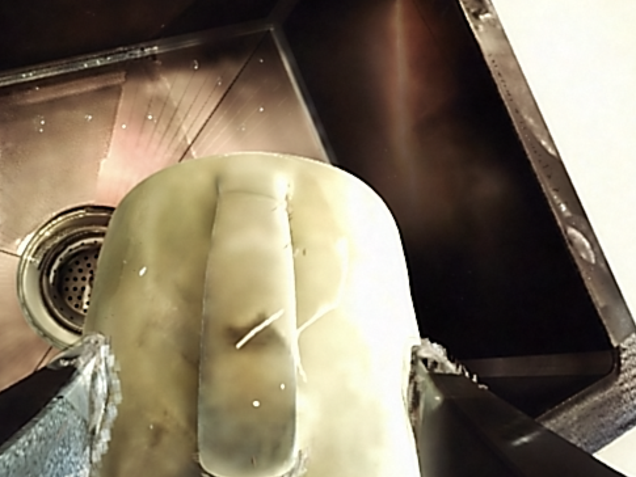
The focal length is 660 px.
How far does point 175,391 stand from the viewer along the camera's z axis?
0.415ft

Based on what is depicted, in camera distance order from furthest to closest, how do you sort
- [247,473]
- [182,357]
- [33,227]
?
[33,227] → [182,357] → [247,473]

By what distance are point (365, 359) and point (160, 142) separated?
0.43 m

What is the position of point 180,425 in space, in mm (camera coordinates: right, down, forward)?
(-26, 35, 123)

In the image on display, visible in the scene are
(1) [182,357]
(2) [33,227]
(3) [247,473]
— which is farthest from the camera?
(2) [33,227]

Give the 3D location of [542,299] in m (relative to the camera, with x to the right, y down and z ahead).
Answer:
(0.140, 0.038, 0.423)

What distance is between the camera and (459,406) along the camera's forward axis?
8.6 centimetres

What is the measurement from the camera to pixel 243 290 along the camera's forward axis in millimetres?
94

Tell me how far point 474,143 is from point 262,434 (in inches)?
14.37

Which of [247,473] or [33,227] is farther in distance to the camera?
[33,227]

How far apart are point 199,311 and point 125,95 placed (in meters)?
0.43

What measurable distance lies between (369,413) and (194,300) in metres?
0.04

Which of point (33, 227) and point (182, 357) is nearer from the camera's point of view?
point (182, 357)

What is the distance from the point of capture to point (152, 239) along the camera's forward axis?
0.15m

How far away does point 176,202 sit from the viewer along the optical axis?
0.492ft

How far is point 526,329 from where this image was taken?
0.44m

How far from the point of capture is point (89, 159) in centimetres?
50.1

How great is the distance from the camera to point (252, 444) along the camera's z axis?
91mm

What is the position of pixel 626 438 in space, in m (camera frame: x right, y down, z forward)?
(0.171, 0.112, 0.382)

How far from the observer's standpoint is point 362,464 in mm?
127

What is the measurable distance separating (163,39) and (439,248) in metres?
0.28
